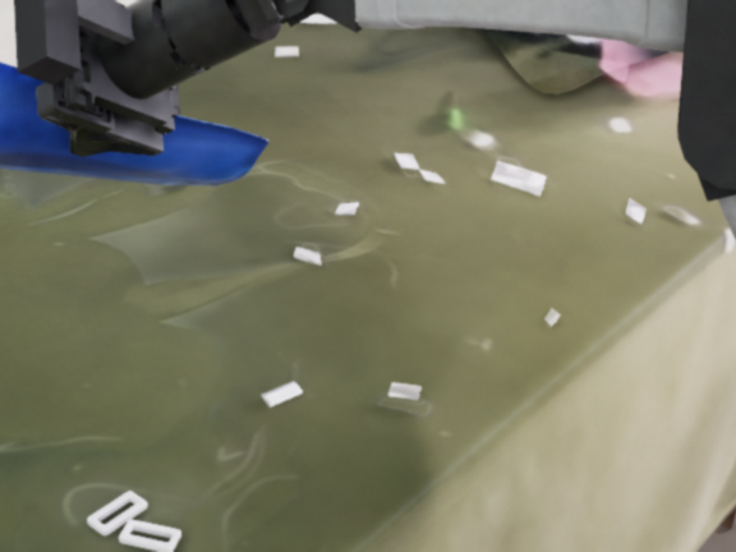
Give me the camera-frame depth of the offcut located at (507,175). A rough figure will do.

116cm

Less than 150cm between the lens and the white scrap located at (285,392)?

Yes

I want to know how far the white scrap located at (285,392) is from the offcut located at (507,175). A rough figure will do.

40cm

